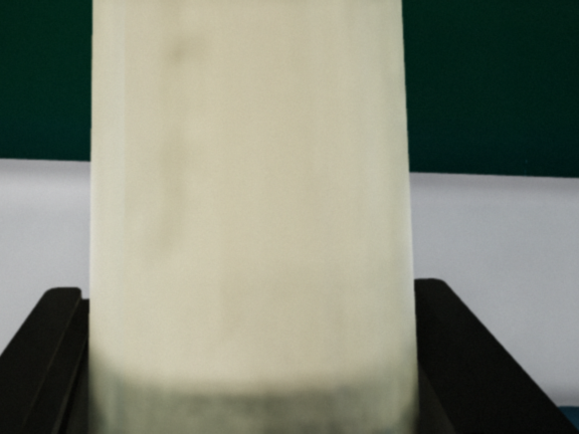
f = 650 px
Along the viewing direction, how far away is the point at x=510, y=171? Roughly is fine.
It's about 15 cm away.
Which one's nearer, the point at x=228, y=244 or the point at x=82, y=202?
It's the point at x=228, y=244.
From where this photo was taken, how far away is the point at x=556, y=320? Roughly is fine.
The point at x=556, y=320 sits about 15 cm away.
